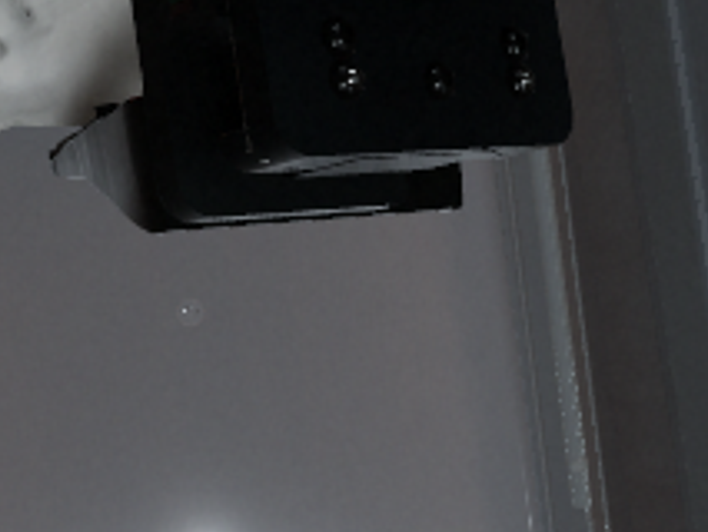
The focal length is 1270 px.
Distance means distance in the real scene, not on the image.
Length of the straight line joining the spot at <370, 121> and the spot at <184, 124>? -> about 2.7 centimeters
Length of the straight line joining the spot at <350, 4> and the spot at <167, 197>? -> about 3.8 centimeters
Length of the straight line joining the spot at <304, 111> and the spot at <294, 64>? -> about 0.6 centimeters
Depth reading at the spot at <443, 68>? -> about 18.5 centimeters
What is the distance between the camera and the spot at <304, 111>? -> about 16.8 centimeters
